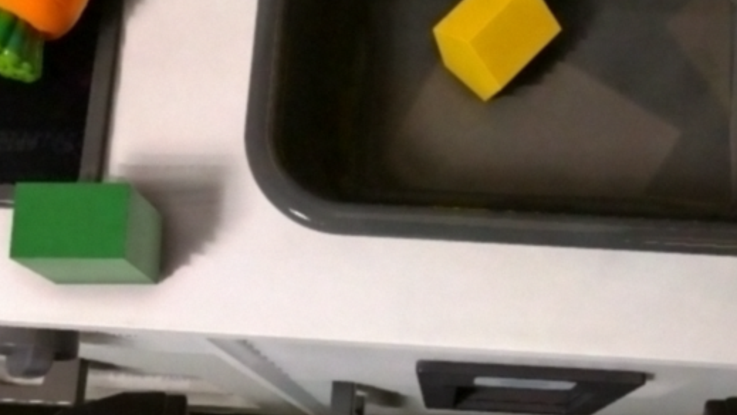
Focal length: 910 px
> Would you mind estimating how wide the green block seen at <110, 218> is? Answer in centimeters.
5.2 centimeters
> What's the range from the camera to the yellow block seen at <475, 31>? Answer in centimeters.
38.1 centimeters
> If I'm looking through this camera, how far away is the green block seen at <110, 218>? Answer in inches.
11.9 inches
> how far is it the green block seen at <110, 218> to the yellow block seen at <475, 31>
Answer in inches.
6.7 inches
